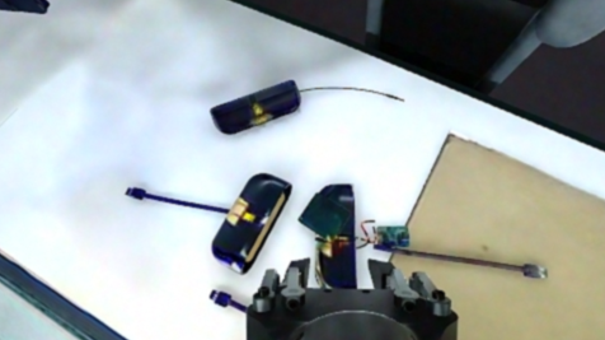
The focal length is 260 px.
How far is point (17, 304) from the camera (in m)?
0.239
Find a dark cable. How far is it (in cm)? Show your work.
Pixel: (534, 270)
Edge pixels: (373, 244), (547, 273)
Size in pixels = sqrt((547 - 373)^2 + (273 - 244)^2) = 176 px
Physical size ≈ 15.6 cm
Depth = focal length * physical size / size in pixels = 260 * 15.6 / 176 = 23.0 cm
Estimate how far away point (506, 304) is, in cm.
22.8
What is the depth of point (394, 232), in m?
0.249
